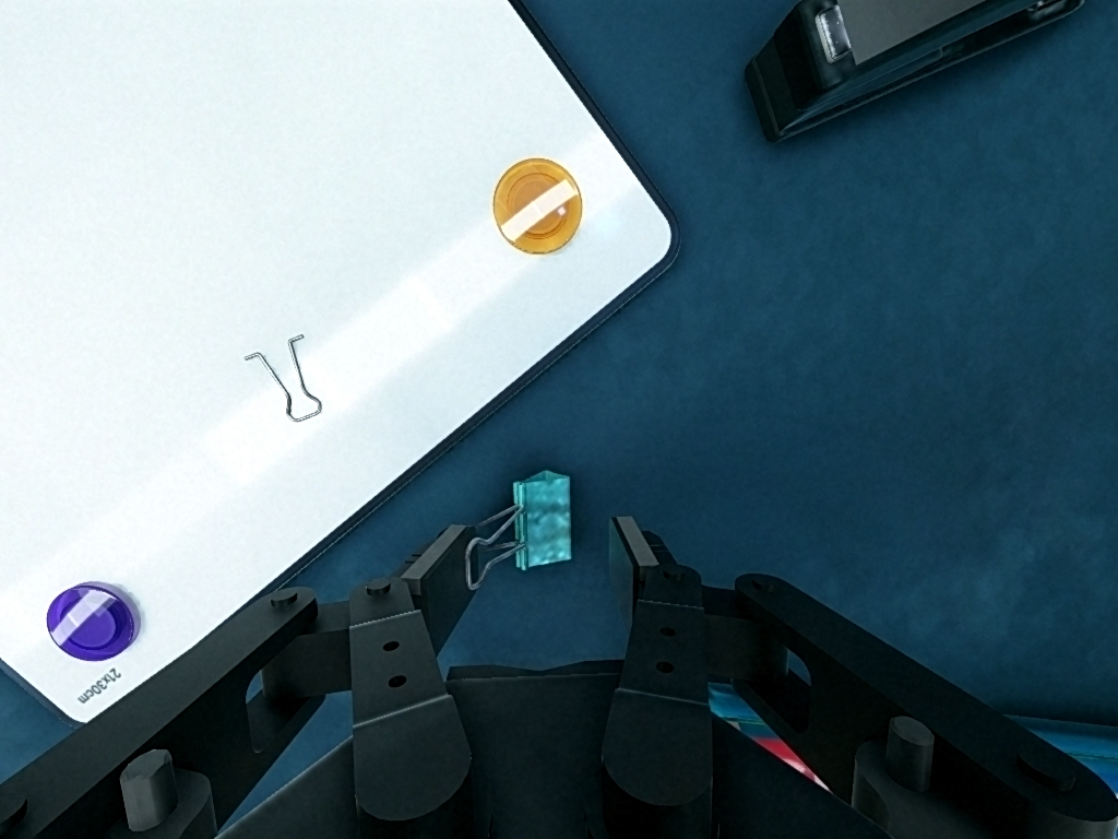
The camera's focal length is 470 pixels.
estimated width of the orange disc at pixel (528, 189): 3.0 cm.
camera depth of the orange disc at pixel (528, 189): 15.6 cm.
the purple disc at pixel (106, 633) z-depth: 17.3 cm.
